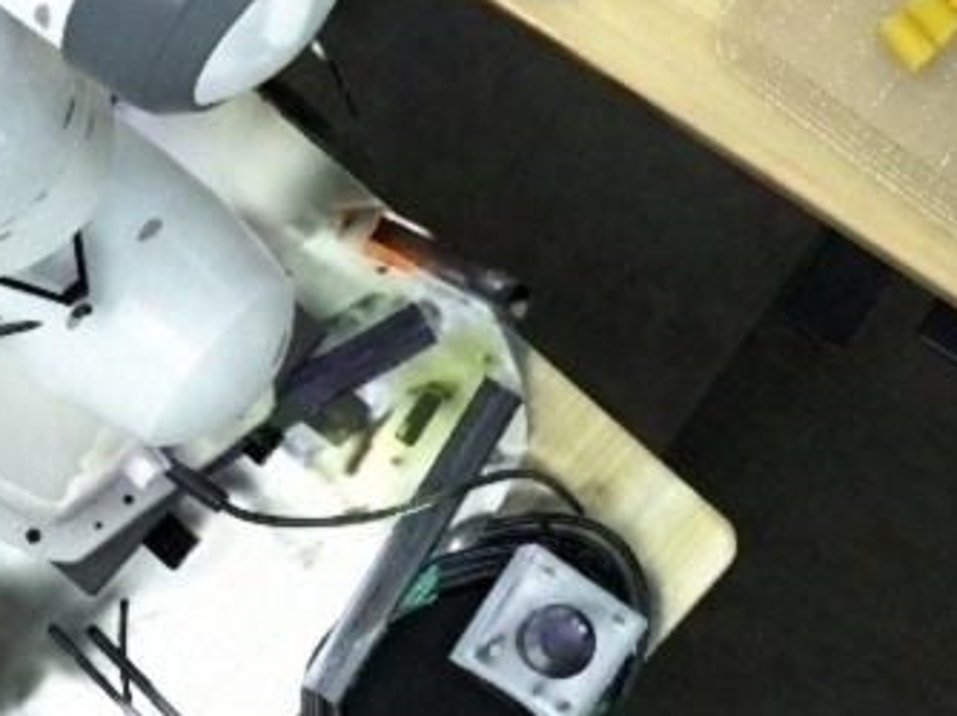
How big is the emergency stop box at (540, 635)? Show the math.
Real size ≈ 8.8 cm
Edges: (481, 596), (610, 682)
Apparent size = √((610 - 481)² + (682 - 596)²) = 155 px
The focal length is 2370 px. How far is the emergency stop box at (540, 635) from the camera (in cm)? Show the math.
Depth = focal length · real size / apparent size = 2370 · 8.8 / 155 = 134.6 cm
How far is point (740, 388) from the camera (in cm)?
221.0
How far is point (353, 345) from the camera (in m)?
1.368
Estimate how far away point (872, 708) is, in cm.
218.4
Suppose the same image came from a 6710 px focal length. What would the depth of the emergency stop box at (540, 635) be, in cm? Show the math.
Depth = focal length · real size / apparent size = 6710 · 8.8 / 155 = 381.0 cm
